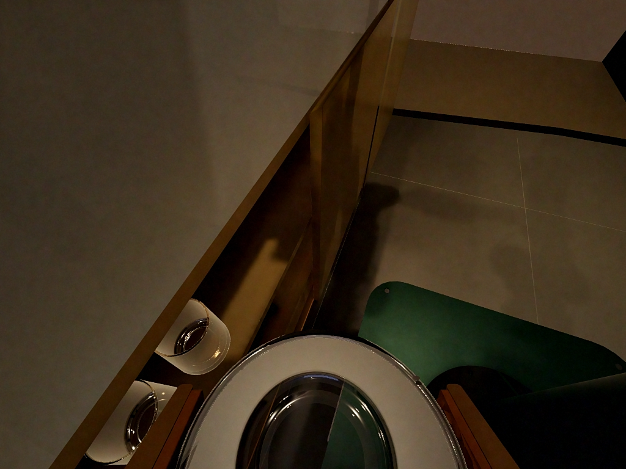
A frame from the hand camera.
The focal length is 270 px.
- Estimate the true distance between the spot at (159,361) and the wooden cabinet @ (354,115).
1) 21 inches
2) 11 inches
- 1) 21 inches
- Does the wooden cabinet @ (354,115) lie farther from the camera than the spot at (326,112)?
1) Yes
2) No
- 1) Yes
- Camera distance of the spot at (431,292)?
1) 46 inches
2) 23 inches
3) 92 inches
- 2) 23 inches
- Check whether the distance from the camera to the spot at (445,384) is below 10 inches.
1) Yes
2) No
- 2) No
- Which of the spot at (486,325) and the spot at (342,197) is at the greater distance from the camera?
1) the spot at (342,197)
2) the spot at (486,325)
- 1) the spot at (342,197)
